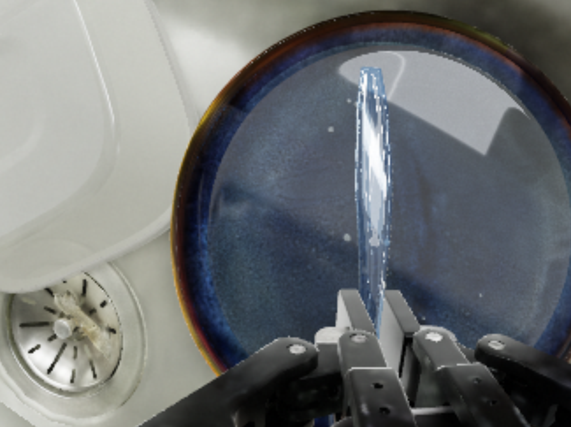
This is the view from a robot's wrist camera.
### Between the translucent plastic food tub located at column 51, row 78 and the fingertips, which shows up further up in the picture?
the translucent plastic food tub located at column 51, row 78

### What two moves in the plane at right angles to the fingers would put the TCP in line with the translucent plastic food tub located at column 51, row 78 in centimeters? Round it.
left 14; up 10

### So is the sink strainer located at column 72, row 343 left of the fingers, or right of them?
left

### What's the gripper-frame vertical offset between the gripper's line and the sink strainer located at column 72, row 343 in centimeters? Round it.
down 6

